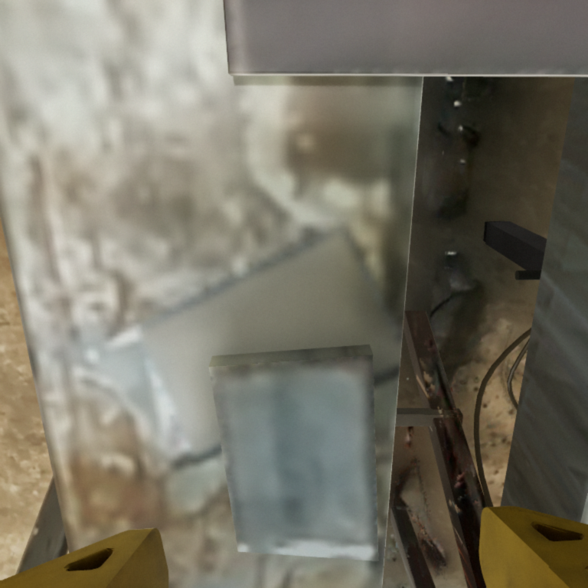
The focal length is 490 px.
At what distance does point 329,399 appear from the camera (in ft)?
0.313

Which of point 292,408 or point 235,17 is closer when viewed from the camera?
point 235,17

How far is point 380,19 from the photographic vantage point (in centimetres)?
7.3

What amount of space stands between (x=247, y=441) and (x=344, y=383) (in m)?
0.023

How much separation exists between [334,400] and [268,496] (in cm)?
2.7

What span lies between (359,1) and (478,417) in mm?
775

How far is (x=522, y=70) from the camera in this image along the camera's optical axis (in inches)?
2.99

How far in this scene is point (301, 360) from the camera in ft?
0.304

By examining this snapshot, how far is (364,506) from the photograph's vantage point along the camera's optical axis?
104mm

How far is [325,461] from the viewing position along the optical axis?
0.100m

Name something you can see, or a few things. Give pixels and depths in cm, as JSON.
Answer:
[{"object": "small gray plate", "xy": [293, 494], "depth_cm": 10.3}]

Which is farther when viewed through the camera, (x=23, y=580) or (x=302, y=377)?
(x=302, y=377)

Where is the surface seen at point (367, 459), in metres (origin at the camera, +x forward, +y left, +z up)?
(0.100, -0.015, -0.034)

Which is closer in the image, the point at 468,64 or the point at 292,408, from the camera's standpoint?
the point at 468,64

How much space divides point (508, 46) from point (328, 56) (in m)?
0.027

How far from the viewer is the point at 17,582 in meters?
0.069

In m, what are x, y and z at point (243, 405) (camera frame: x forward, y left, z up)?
(0.096, 0.010, -0.022)

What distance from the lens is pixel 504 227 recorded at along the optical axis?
0.885 m
